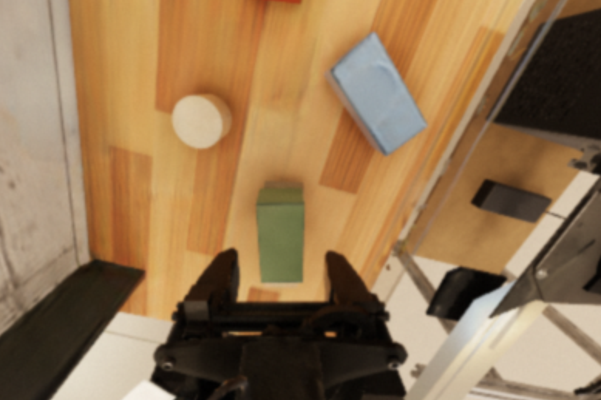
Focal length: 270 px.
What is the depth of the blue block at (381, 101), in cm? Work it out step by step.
Real size: about 5.9 cm
Opposite edges: (347, 50), (407, 140)
Size in pixels = sqrt((407 - 347)^2 + (140 - 50)^2) = 108 px
Distance from the camera = focal length * real size / size in pixels = 270 * 5.9 / 108 = 14.8 cm
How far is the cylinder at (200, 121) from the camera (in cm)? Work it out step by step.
Real size: about 3.4 cm
Opposite edges: (173, 121), (231, 121)
Size in pixels = 231 - 173 = 58 px
Distance from the camera = focal length * real size / size in pixels = 270 * 3.4 / 58 = 15.8 cm
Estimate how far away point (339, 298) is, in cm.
12.5
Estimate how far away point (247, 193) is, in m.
0.205
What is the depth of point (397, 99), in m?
0.148
